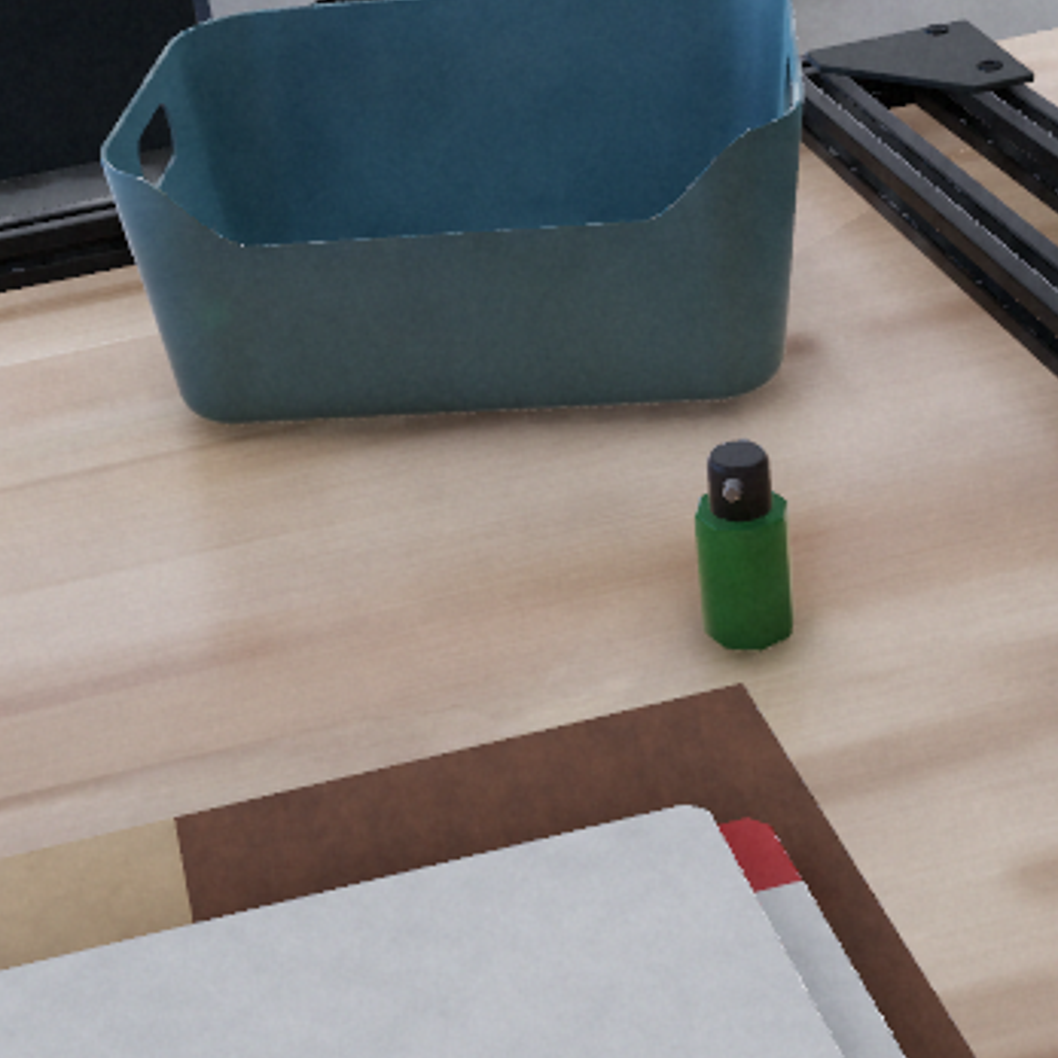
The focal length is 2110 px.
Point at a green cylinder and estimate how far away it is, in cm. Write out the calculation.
Position in the image: (751, 547)
Opposite edges: (737, 442), (749, 649)
Span in the image = √((749 − 737)² + (649 − 442)²) = 207 px
Actual span ≈ 4.9 cm
Depth = focal length × actual span / span in the image = 2110 × 4.9 / 207 = 49.9 cm
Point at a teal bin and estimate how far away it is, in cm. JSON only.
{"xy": [602, 218], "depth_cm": 69.0}
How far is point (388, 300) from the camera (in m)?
0.58
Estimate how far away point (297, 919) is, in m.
0.23
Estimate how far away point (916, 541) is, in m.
0.52
